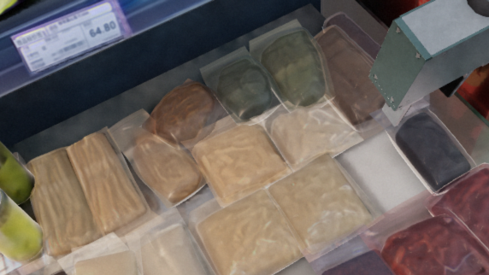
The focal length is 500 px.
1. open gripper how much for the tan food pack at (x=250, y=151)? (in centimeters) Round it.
Close to 11 cm.
